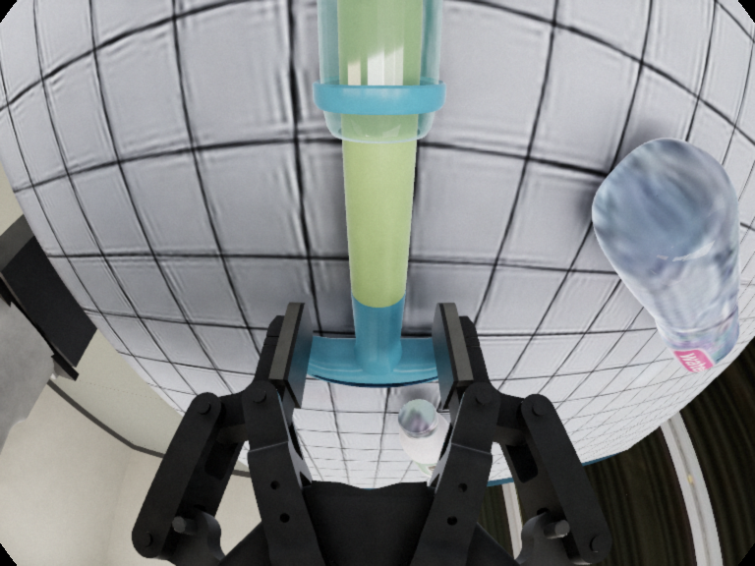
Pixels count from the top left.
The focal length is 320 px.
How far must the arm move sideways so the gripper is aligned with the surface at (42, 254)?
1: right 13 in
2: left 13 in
2: left 13 in
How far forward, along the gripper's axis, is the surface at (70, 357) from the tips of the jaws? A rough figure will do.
1 in
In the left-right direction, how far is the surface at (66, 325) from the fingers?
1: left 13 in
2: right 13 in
1: left 13 in
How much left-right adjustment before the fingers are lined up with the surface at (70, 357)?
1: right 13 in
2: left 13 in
2: left 13 in
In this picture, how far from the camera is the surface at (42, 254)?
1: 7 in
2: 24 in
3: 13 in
1: 7 in
